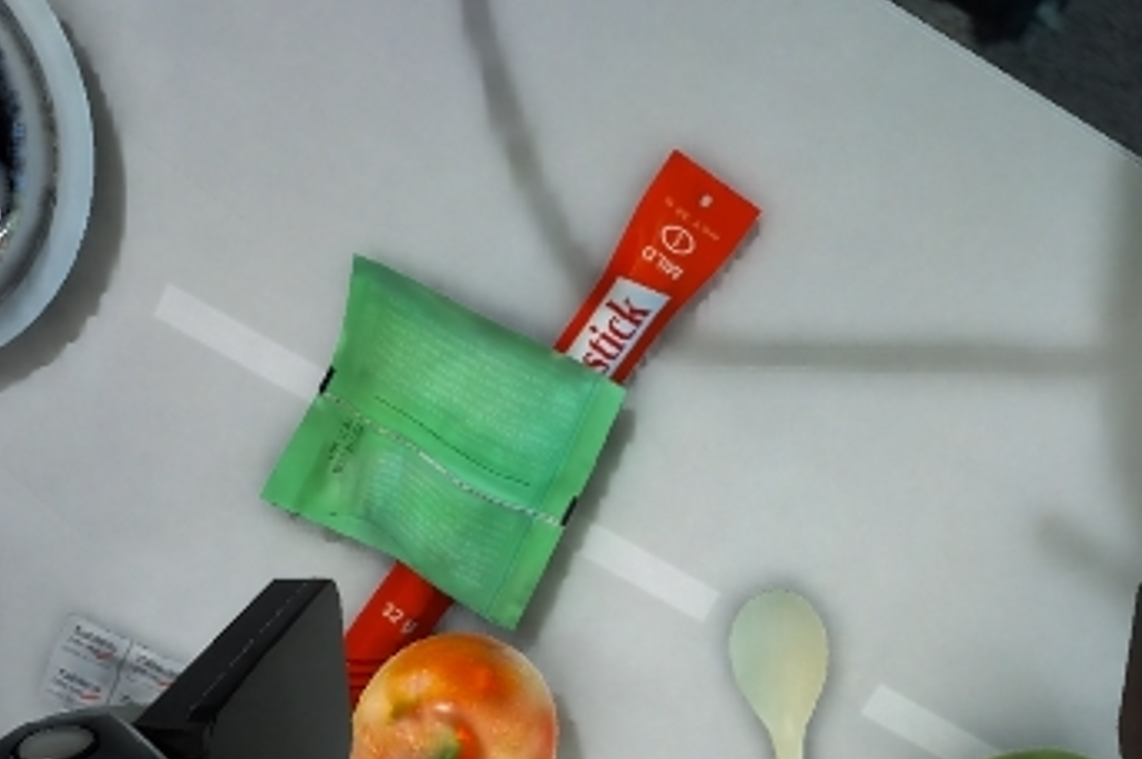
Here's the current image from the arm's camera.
**Jaw opening for the green snack packet at pixel (x=497, y=424), in millimetres?**
97 mm.

**Depth of the green snack packet at pixel (x=497, y=424) from the viewer, in millimetres?**
377 mm.

**How far is the red packet at pixel (x=697, y=228) from me, looking through this camera, in millimetres?**
374 mm.

